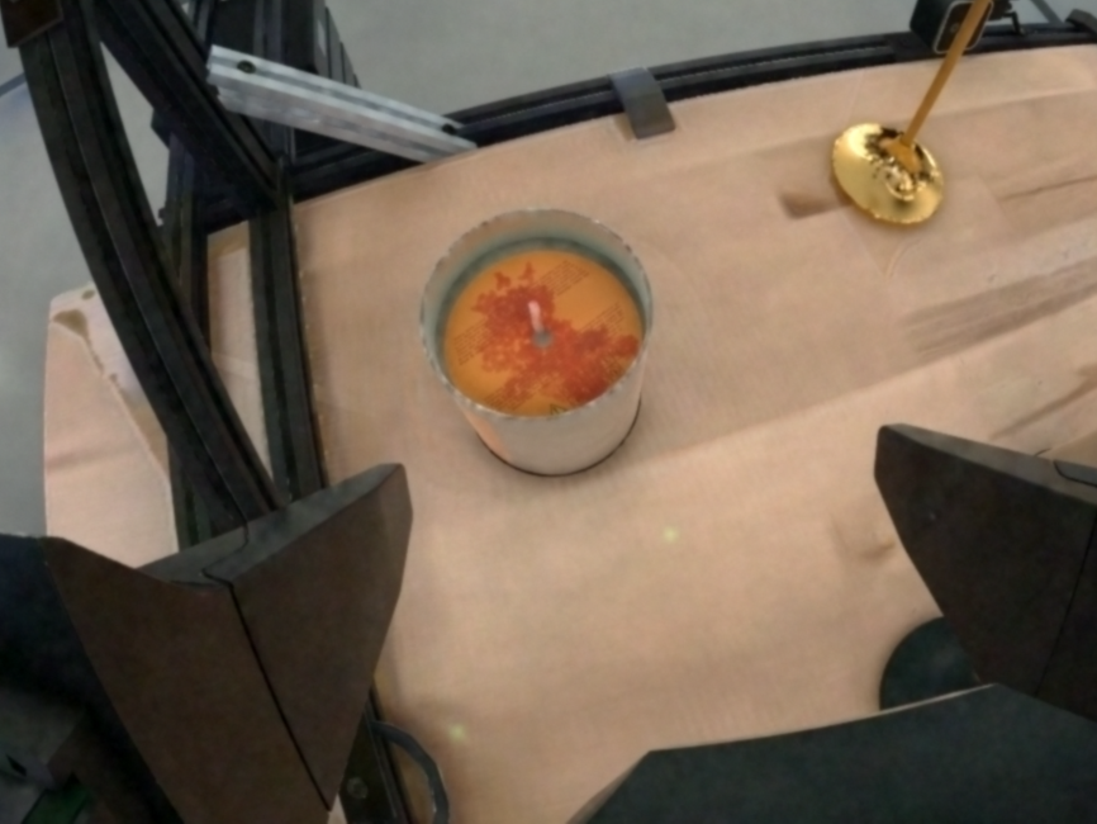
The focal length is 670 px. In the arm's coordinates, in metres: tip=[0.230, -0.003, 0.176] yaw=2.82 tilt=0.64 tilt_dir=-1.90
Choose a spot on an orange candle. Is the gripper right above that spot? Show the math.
Orange candle: pixel (519, 439)
Going straight down, the gripper lands at: (620, 553)
Gap right in the image: about -0.032 m
Gap up in the image: about 0.037 m
Image right, in the arm's axes = (cos(yaw), sin(yaw)) = (cos(2.82), sin(2.82)) = (-0.949, 0.316)
Image up, in the arm's axes = (-sin(yaw), cos(yaw)) = (-0.316, -0.949)
Move = gap right * image right + gap up * image up = -0.032 * (-0.949, 0.316) + 0.037 * (-0.316, -0.949) = (0.019, -0.045) m
Target = tip + move = (0.230, -0.003) + (0.019, -0.045) = (0.249, -0.048) m
Distance to move = sqrt(0.019^2 + (-0.045)^2) = 0.049 m
Lined up (within 0.02 m)? 0.049 >= 0.02, so no
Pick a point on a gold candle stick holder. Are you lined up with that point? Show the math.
Gold candle stick holder: pixel (868, 178)
Going straight down, the gripper lands at: (620, 553)
Gap right in the image: about 0.147 m
Gap up in the image: about 0.173 m
Image right, in the arm's axes = (cos(yaw), sin(yaw)) = (cos(2.82), sin(2.82)) = (-0.949, 0.316)
Image up, in the arm's axes = (-sin(yaw), cos(yaw)) = (-0.316, -0.949)
Move = gap right * image right + gap up * image up = 0.147 * (-0.949, 0.316) + 0.173 * (-0.316, -0.949) = (-0.194, -0.118) m
Target = tip + move = (0.230, -0.003) + (-0.194, -0.118) = (0.036, -0.121) m
Distance to move = sqrt((-0.194)^2 + (-0.118)^2) = 0.227 m
Lined up (within 0.02 m)? 0.227 >= 0.02, so no
